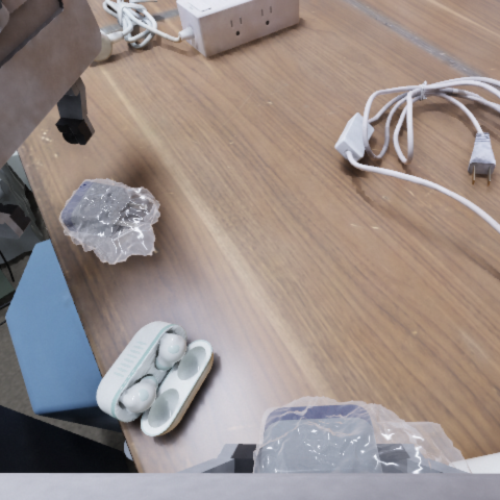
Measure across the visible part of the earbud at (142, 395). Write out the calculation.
True span ~ 2.1 cm
Edges: (126, 406), (158, 385)
Apparent span = sqrt((158 - 126)**2 + (406 - 385)**2) = 38 px
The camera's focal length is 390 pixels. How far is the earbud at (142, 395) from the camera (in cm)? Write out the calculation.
Depth = focal length * true span / apparent span = 390 * 2.1 / 38 = 21.6 cm
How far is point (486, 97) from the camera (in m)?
0.429
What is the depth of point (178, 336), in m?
0.236
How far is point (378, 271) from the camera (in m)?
0.298
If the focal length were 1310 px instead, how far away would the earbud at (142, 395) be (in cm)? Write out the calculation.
Depth = focal length * true span / apparent span = 1310 * 2.1 / 38 = 72.4 cm
